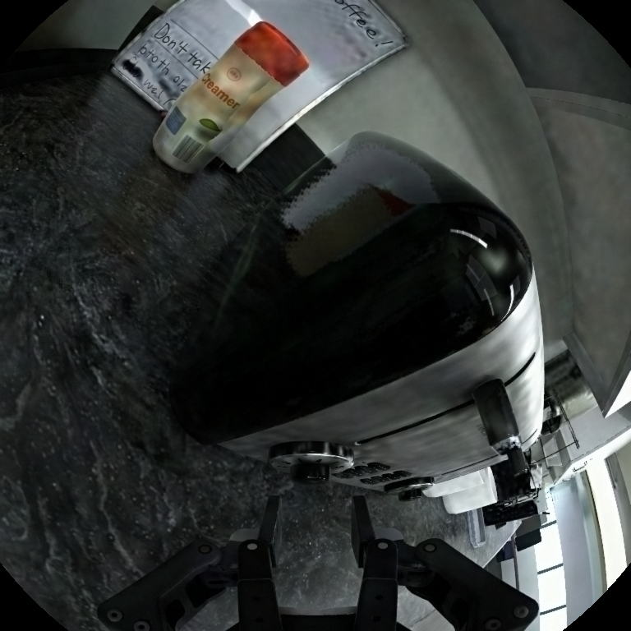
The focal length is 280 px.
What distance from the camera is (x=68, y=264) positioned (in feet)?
0.383

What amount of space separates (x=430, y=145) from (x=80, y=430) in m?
0.549

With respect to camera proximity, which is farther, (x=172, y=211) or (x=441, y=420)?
(x=172, y=211)

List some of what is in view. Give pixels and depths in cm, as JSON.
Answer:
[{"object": "coffee creamer bottle", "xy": [243, 91], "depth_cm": 18.7}]

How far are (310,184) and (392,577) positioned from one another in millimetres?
215

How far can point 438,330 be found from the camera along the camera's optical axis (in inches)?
2.90

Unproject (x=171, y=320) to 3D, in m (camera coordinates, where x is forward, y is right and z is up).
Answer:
(0.168, -0.097, -0.004)

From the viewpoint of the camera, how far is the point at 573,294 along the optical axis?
56.8 centimetres

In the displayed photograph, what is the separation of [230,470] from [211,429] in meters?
0.043

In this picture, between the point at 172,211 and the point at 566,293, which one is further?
the point at 566,293

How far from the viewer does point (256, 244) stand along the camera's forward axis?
174mm

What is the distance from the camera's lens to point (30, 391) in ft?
0.248

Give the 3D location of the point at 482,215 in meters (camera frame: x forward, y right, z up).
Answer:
(0.065, 0.048, 0.028)

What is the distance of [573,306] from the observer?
1.943 feet

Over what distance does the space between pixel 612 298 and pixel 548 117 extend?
0.404 metres

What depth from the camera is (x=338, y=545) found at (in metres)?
0.173

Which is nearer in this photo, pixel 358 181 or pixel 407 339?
pixel 407 339

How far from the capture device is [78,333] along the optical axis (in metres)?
0.110
